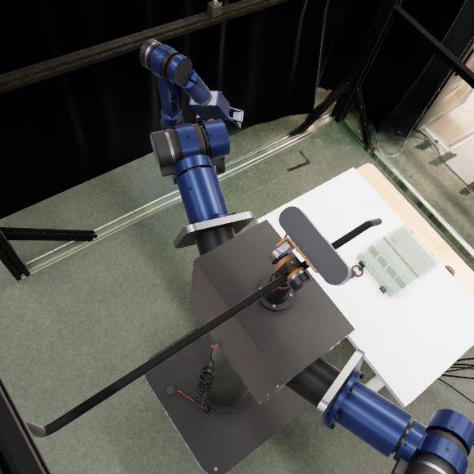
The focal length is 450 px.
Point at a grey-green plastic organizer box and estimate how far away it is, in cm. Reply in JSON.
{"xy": [385, 265], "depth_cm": 161.8}
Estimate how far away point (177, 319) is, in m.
2.132
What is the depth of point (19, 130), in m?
1.744
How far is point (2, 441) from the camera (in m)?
0.391
